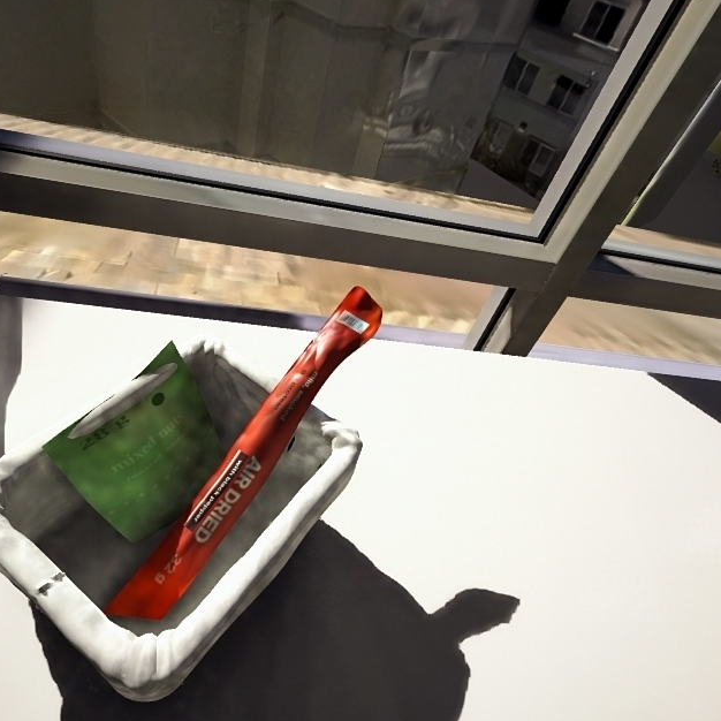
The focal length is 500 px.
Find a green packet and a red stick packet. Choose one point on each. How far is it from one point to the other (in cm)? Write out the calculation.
Green packet: at (121, 468), depth ≈ 30.1 cm
Red stick packet: at (248, 477), depth ≈ 31.2 cm
Offset in the image plane ≈ 7.5 cm
Depth offset = 31.2 - 30.1 = 1.1 cm
Straight-line distance = √(offset in the image plane² + depth offset²) = √(7.5² + 1.1²) = 7.6 cm
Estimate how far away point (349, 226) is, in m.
0.59
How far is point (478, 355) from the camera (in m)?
0.56
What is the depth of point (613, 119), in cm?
56.1
